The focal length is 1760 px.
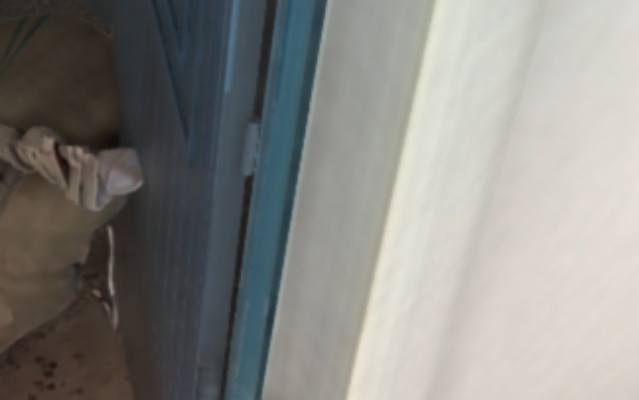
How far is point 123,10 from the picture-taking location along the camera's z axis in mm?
3182

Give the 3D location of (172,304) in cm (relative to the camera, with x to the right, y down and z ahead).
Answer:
(-24.3, 17.3, 290.9)

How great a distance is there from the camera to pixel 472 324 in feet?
8.769

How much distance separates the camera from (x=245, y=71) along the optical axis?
2.244 m

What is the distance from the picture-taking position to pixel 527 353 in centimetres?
291.2

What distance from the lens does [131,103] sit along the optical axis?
3.167m

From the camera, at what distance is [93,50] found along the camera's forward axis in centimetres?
340.6

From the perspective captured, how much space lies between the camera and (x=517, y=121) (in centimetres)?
233.7

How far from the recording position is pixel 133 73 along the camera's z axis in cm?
311.2

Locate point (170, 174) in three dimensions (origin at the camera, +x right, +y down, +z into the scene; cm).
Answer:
(-23.8, -4.1, 281.0)

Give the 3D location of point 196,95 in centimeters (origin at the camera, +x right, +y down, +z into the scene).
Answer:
(-17.3, -14.7, 247.0)

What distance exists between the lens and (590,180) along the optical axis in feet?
8.631
